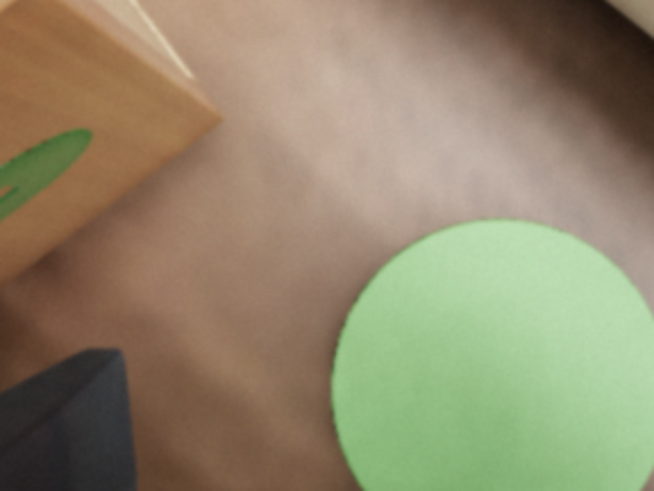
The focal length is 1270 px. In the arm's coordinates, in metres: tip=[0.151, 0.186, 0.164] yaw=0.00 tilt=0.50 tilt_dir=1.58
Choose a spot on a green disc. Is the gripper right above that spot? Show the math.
Green disc: at (562, 410)
Going straight down, the gripper lands at: (463, 341)
Gap right in the image ≈ 0.012 m
Gap up in the image ≈ -0.009 m
Image right, in the arm's axes = (cos(yaw), sin(yaw)) = (cos(0.00), sin(0.00)) = (1.000, 0.000)
Image up, in the arm's axes = (-sin(yaw), cos(yaw)) = (0.000, 1.000)
Move = gap right · image right + gap up · image up = 0.012 · (1.000, 0.000) + (-0.009) · (0.000, 1.000) = (0.012, -0.009) m
New position = tip + move = (0.151, 0.186) + (0.012, -0.009) = (0.163, 0.177) m
Length of the move = √(0.012² + (-0.009)²) = 0.015 m
Lined up (within 0.02 m)? 0.015 < 0.02, so yes
